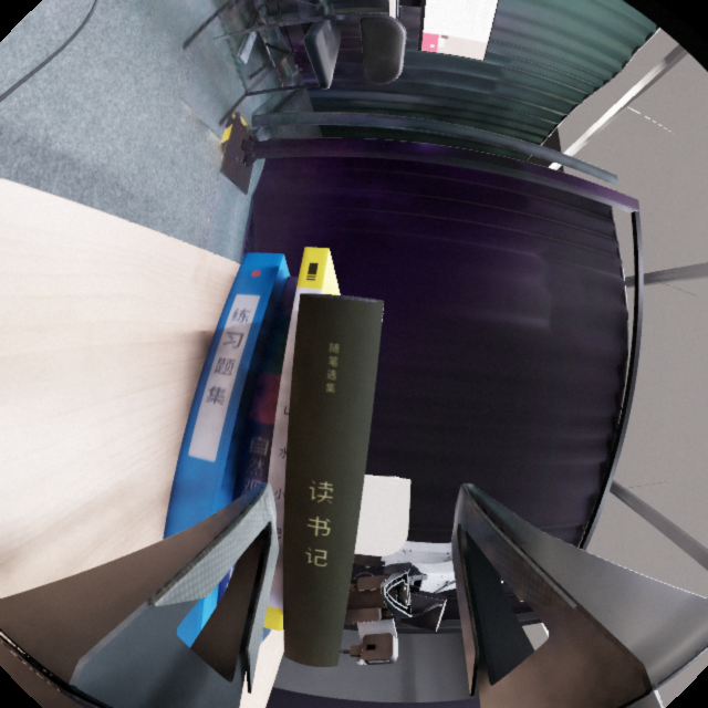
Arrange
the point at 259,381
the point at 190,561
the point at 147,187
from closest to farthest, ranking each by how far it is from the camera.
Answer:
the point at 190,561, the point at 259,381, the point at 147,187

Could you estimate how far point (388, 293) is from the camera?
60.21 inches

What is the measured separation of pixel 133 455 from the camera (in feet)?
0.363

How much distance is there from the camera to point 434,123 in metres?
1.337

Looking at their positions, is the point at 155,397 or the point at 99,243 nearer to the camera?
the point at 99,243

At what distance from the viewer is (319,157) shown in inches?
63.95

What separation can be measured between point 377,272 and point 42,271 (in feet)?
4.934

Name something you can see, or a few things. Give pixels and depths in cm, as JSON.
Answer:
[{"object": "black hardcover book", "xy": [329, 522], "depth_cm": 12.6}, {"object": "blue book", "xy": [251, 332], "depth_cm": 17.7}]

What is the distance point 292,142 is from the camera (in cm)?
135.0

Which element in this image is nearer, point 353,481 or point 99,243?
point 99,243

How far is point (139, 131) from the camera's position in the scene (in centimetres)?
67.1

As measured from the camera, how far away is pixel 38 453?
0.062 m

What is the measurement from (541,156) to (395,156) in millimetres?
848

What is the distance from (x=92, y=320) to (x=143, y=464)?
0.224 feet

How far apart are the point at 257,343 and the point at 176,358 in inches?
1.88

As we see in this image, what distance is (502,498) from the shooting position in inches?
59.30

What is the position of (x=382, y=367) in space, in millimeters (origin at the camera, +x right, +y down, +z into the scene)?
(132, 65, 1512)

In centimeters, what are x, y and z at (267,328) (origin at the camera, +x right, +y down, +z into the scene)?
(-5.2, -1.6, 19.0)
